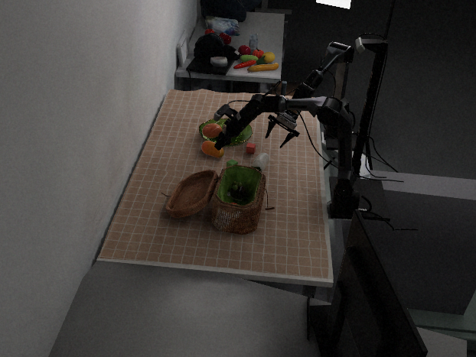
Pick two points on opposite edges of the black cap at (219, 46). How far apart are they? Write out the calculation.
Real size ≈ 23.8 cm
Opposite edges: (195, 43), (234, 48)
Size in the image = √((234 - 195)² + (48 - 43)²) = 39 px
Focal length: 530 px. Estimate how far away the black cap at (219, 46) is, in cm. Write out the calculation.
Depth = focal length × real size / size in the image = 530 × 23.8 / 39 = 323.4 cm
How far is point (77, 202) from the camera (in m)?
1.607
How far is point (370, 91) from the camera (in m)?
1.996
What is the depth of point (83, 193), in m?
1.649
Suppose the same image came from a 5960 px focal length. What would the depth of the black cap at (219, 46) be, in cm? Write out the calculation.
Depth = focal length × real size / size in the image = 5960 × 23.8 / 39 = 3637.1 cm
